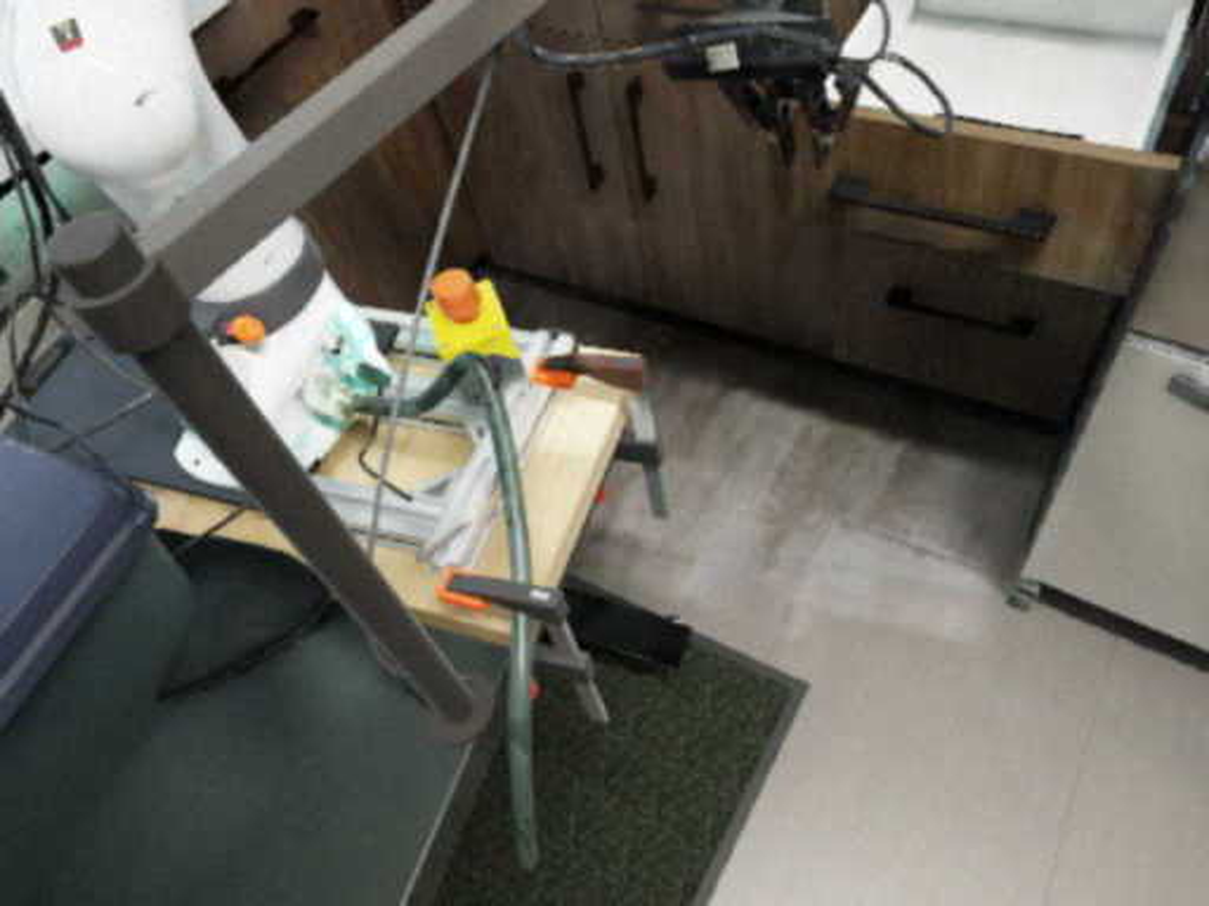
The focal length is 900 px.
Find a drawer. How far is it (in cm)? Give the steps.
Location: (952, 310)
Edge pixels: (840, 301), (1090, 364)
Size in the image = sqrt((1090 - 840)^2 + (364 - 301)^2) = 258 px
Real size ≈ 39.1 cm
Depth = focal length * real size / size in the image = 900 * 39.1 / 258 = 136.4 cm
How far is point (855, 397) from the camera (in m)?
1.697
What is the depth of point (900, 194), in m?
0.943
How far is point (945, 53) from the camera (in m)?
1.104
